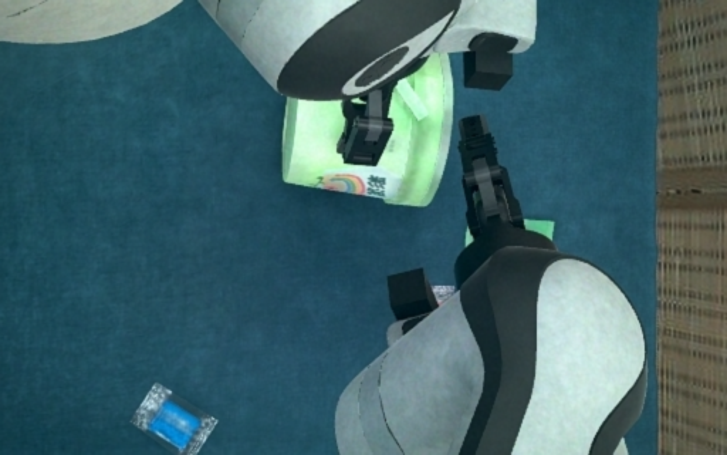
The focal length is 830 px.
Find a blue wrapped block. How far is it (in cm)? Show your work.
Pixel: (183, 424)
Opposite edges: (143, 402), (204, 443)
Apparent span = √((204 - 143)² + (443 - 402)²) = 73 px
Physical span ≈ 6.6 cm
Distance = focal length · physical span / apparent span = 830 · 6.6 / 73 = 75.0 cm
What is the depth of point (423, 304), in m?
0.544
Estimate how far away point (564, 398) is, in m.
0.347
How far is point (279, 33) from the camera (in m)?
0.374
